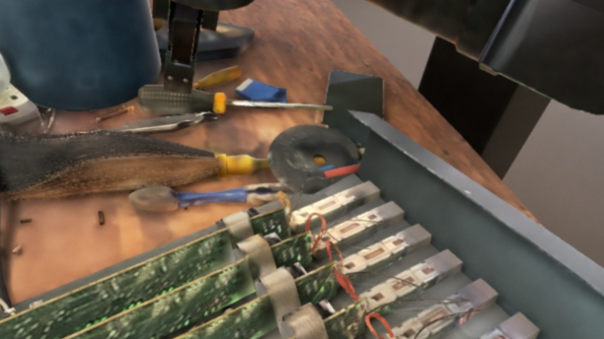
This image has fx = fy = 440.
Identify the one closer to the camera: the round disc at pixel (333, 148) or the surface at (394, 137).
Looks like the surface at (394, 137).

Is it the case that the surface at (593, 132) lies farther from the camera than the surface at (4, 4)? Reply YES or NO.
YES

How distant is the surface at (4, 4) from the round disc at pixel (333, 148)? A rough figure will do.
About 34 centimetres, straight-line.

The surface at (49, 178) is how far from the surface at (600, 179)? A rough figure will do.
I'd say 187 centimetres.

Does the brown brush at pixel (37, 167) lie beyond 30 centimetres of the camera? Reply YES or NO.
YES

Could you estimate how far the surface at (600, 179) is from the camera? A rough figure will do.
Around 168 centimetres.

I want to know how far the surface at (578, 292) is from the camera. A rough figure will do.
27 centimetres from the camera.

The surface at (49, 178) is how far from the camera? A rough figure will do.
Around 41 centimetres.

